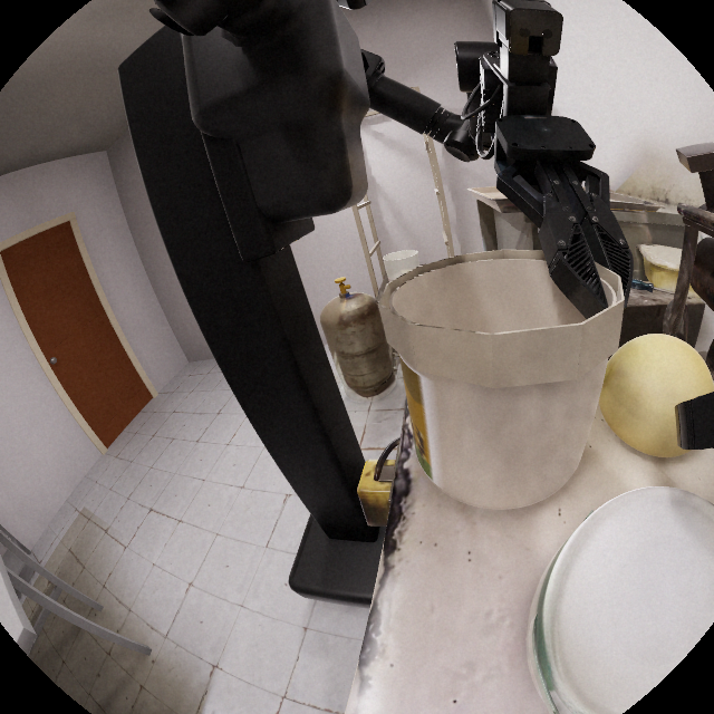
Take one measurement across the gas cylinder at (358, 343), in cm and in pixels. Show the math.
Physical size ≈ 77.4 cm
Edge pixels: (337, 279), (377, 399)
Size in the image = √((377 − 337)² + (399 − 279)²) = 126 px
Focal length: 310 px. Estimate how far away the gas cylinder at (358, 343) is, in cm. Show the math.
Distance = focal length × physical size ÷ size in the image = 310 × 77.4 ÷ 126 = 190.4 cm
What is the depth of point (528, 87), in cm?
15.1
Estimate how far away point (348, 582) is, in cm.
77.5
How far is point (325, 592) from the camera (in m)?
0.76
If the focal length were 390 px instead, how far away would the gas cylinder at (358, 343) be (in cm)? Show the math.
Distance = focal length × physical size ÷ size in the image = 390 × 77.4 ÷ 126 = 239.6 cm
